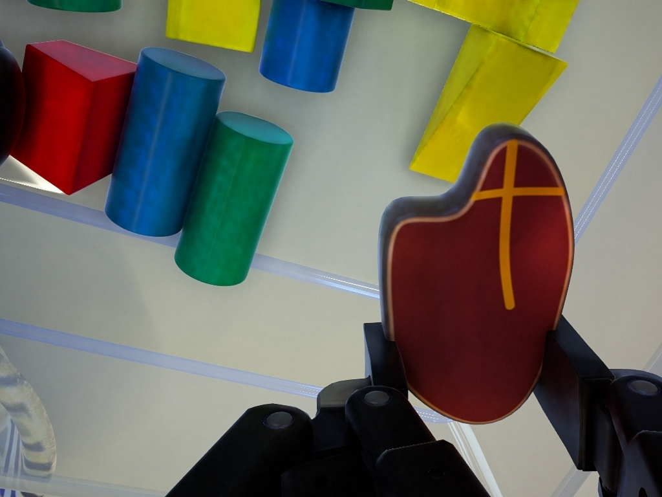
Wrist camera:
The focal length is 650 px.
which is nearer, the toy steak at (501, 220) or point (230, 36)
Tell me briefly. The toy steak at (501, 220) is nearer the lens.
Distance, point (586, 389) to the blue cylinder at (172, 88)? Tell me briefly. I get 15.0 centimetres.
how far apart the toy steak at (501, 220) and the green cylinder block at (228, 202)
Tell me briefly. Just about 11.5 centimetres.
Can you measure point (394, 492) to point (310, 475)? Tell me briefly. 2.6 centimetres
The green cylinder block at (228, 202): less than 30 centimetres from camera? yes
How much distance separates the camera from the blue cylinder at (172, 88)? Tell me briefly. 20.7 centimetres from the camera.
